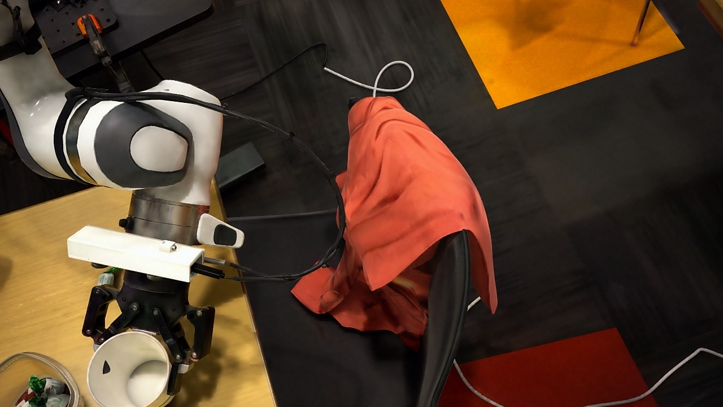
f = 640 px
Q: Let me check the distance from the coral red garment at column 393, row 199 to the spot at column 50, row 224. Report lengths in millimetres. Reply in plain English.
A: Looks like 489 mm.
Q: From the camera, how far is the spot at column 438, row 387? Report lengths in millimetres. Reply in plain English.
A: About 731 mm.
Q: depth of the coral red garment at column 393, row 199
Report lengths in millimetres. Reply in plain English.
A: Roughly 847 mm.
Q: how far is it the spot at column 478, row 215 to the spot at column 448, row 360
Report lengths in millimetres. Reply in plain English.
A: About 188 mm apart.
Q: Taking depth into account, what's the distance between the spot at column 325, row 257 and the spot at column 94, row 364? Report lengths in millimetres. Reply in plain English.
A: 292 mm
